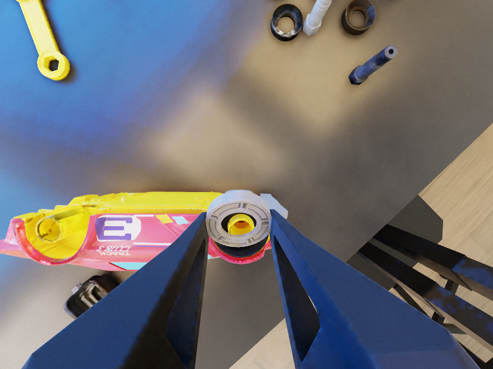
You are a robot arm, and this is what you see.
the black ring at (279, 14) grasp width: 0.038 metres
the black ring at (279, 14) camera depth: 0.220 metres
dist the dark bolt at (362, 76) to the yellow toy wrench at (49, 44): 0.387 metres
